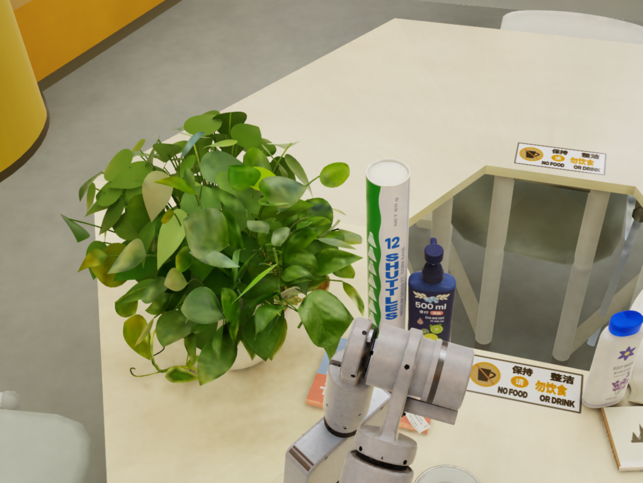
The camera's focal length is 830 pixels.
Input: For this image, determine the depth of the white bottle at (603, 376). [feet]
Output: about 4.3 ft
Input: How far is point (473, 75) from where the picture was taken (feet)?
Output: about 7.0 ft
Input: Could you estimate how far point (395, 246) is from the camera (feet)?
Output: about 4.3 ft
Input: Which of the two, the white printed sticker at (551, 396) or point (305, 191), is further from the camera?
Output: point (305, 191)
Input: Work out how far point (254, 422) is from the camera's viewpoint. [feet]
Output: about 4.6 ft
